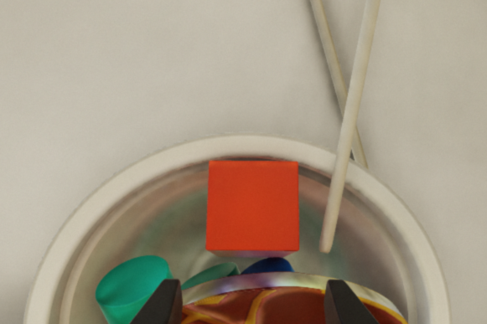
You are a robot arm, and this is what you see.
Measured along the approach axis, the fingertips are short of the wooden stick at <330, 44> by twelve centimetres.
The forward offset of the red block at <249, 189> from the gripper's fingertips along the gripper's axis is three centimetres.
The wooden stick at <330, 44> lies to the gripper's right.
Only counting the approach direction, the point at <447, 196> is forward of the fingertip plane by ten centimetres.
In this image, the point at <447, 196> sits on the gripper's right.
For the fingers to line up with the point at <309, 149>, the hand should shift two centimetres to the right.
